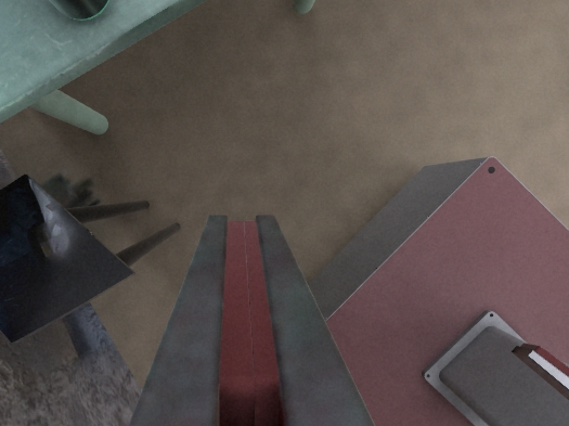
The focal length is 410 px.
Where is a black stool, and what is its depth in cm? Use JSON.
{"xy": [25, 257], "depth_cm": 42.7}
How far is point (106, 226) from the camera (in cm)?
107.8
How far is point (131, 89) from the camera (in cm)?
104.3
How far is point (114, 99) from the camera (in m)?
1.05
